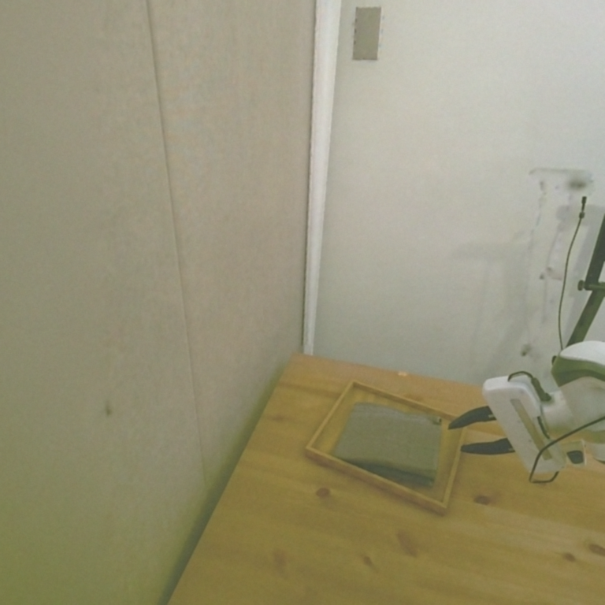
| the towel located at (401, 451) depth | 86 cm. |
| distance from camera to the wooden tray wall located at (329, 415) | 100 cm. |
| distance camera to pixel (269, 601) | 68 cm. |
